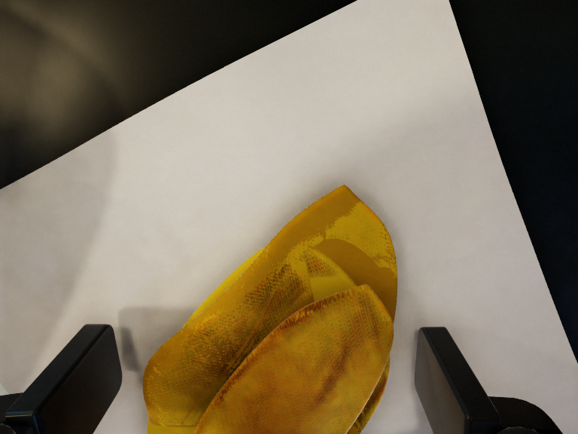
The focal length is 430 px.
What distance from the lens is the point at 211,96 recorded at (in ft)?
0.355

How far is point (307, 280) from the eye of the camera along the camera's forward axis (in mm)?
119

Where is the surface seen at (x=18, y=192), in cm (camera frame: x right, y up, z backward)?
(-7.3, 0.7, -11.8)

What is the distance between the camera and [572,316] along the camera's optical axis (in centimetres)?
13.3

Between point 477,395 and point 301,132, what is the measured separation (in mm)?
73

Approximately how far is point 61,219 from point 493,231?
0.120 meters

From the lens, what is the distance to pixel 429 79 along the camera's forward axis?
108mm

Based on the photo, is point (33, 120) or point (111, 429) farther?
point (111, 429)

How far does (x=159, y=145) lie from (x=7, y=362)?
0.086m

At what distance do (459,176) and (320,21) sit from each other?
5.4cm

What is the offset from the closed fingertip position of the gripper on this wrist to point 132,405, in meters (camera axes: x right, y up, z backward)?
(-0.044, -0.024, -0.002)

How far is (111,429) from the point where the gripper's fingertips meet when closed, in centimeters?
6.2

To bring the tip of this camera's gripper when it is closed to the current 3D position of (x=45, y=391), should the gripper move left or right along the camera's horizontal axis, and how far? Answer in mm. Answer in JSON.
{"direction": "left", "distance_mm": 45}

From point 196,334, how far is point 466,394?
0.068 meters

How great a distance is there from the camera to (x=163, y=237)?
122 millimetres

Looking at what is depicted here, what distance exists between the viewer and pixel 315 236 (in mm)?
115

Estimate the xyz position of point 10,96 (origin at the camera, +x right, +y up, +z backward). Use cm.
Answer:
(-7.2, 3.1, -11.3)

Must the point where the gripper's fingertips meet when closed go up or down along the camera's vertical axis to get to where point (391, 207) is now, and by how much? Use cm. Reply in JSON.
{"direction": "up", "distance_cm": 3.9}

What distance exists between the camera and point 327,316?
11.4 centimetres

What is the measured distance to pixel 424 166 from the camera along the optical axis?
115 millimetres

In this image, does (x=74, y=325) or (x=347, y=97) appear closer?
(x=347, y=97)

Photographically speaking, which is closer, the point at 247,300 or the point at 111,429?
the point at 247,300

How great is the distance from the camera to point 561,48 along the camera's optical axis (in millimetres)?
109

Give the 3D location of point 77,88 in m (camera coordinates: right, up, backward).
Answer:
(-0.055, 0.033, -0.112)

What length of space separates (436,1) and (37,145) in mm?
108
